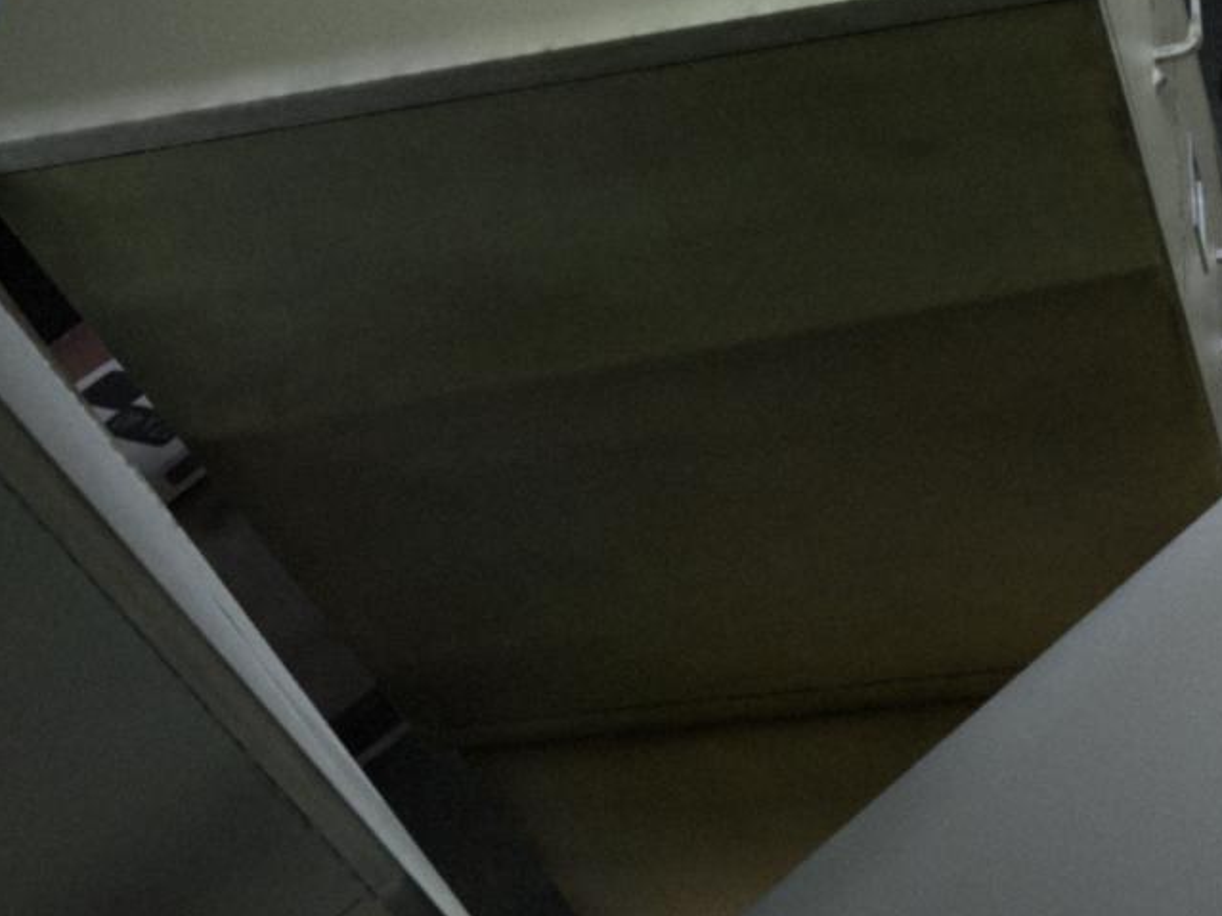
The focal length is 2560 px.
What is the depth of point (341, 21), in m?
1.554
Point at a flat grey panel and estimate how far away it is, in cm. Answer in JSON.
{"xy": [18, 444], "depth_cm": 92.4}
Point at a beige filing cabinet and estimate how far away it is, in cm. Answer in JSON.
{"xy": [438, 215], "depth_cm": 160.6}
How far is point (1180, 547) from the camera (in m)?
1.265
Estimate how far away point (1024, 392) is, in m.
1.723
